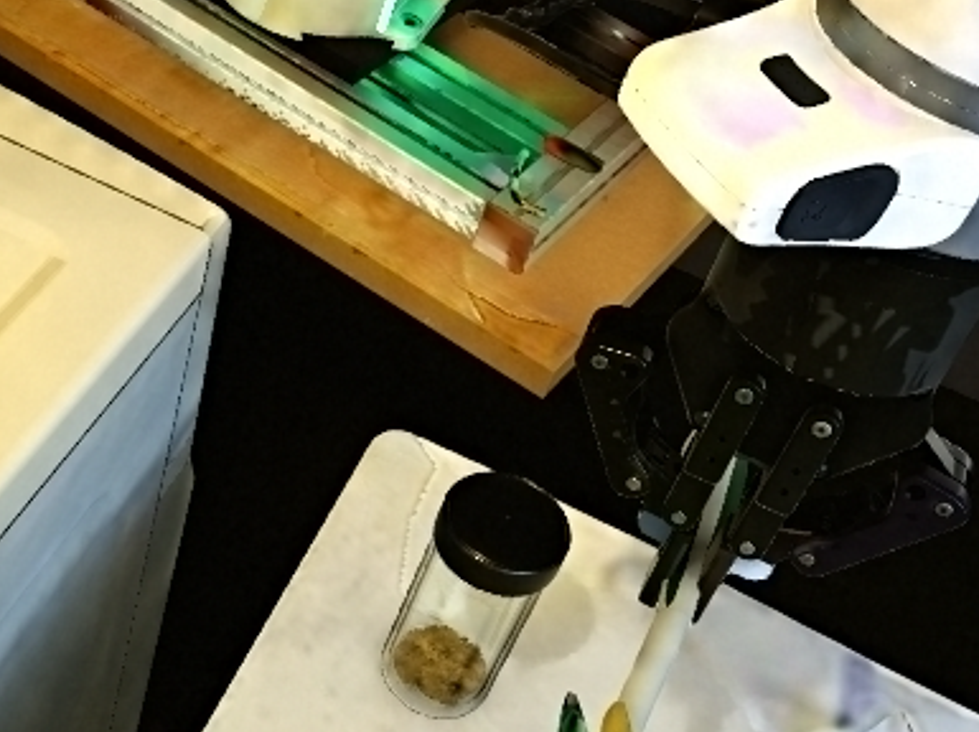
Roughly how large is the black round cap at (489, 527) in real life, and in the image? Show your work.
Real size ≈ 4.9 cm
Endpoints: (442, 504), (561, 563)
Size in the image = √((561 - 442)² + (563 - 504)²) = 133 px
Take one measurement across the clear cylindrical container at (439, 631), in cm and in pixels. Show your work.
Real size ≈ 4.6 cm
Endpoints: (399, 611), (503, 663)
Size in the image = √((503 - 399)² + (663 - 611)²) = 116 px
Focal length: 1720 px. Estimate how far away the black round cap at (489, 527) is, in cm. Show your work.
Distance = focal length · real size / size in the image = 1720 · 4.9 / 133 = 63.4 cm
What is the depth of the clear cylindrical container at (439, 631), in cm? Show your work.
Distance = focal length · real size / size in the image = 1720 · 4.6 / 116 = 68.2 cm
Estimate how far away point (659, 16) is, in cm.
135.0
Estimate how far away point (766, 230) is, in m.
0.430
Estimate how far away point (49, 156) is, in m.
0.773
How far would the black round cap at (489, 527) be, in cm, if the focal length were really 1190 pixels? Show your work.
Distance = focal length · real size / size in the image = 1190 · 4.9 / 133 = 43.8 cm
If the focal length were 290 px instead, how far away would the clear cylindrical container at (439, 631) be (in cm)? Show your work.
Distance = focal length · real size / size in the image = 290 · 4.6 / 116 = 11.5 cm
